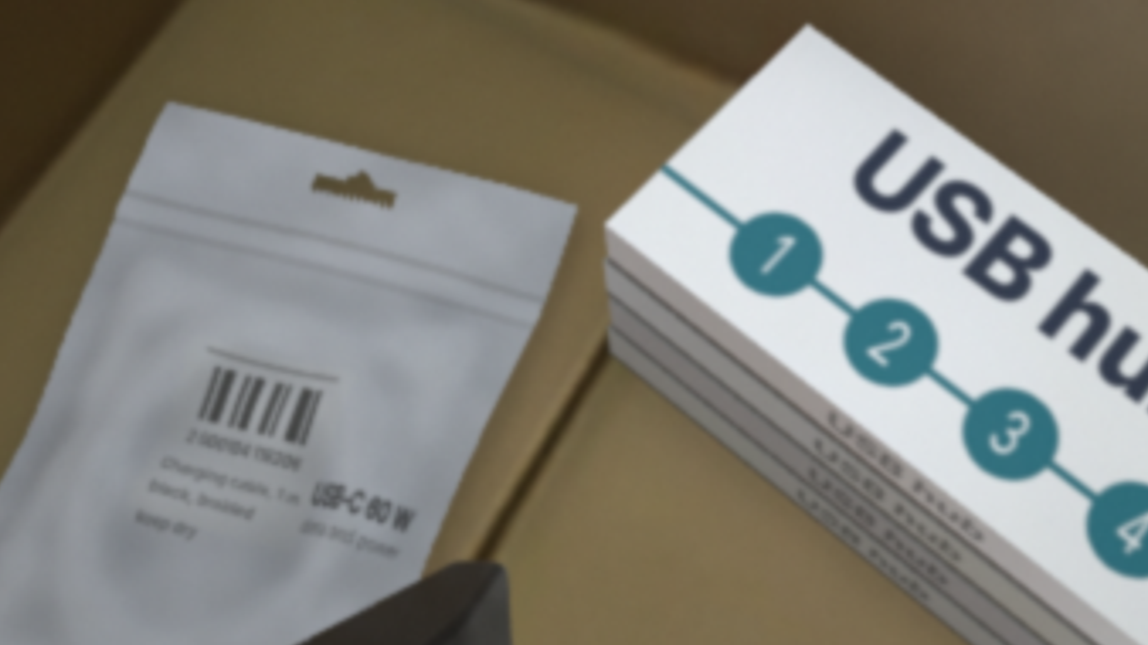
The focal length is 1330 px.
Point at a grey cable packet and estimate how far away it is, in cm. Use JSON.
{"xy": [222, 480], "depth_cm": 31.6}
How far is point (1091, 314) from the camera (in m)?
0.28
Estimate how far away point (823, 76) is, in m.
0.29
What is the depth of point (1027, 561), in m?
0.26
